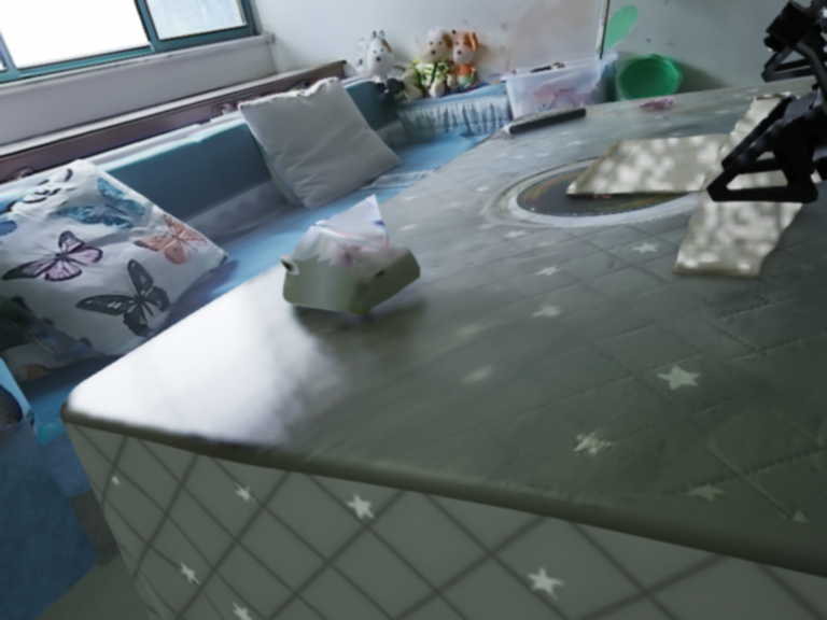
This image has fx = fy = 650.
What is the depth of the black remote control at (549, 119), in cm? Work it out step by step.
Actual size ≈ 15.7 cm
Edge pixels: (506, 130), (585, 110)
Apparent size = √((585 − 506)² + (130 − 110)²) = 81 px
Distance = focal length × actual size / apparent size = 650 × 15.7 / 81 = 126.0 cm
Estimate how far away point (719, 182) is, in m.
0.55
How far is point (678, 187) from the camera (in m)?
0.73
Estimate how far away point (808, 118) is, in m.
0.48
